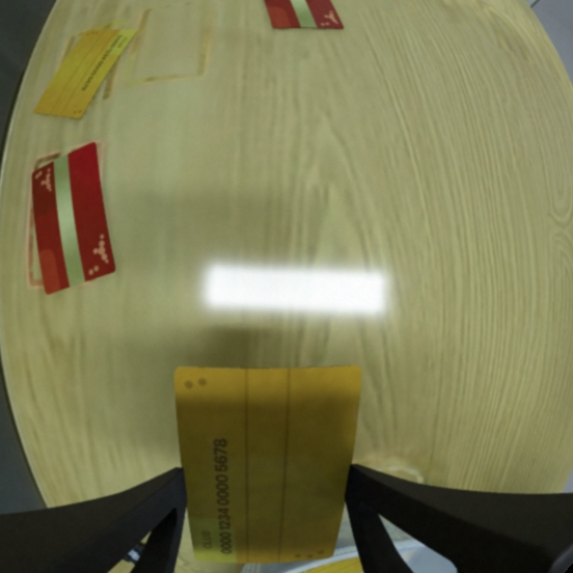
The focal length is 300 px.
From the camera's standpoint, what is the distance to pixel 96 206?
0.142 meters

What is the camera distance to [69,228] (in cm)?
14.0

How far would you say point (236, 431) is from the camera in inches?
3.14

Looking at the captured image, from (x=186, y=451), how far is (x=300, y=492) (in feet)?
0.131

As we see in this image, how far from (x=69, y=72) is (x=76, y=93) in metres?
0.030

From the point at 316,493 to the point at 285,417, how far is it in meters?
0.033

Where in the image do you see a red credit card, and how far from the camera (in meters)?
(86, 238), 0.142 meters

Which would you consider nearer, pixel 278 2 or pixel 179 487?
pixel 179 487

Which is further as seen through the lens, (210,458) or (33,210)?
(33,210)

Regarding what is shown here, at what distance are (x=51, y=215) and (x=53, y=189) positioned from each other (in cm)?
1.7

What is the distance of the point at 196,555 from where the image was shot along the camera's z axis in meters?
0.078

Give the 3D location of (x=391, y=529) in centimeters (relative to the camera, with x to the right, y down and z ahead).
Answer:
(6.3, 13.4, 11.8)

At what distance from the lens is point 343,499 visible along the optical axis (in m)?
0.084

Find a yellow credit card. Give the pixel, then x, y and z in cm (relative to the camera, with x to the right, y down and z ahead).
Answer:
[238,456], at (-1.4, 5.2, 8.0)

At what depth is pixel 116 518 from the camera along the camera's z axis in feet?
0.113

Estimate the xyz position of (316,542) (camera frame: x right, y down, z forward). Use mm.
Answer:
(15, 97, 83)

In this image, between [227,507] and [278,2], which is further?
[278,2]

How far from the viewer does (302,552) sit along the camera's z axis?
82mm

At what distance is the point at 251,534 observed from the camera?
80 millimetres
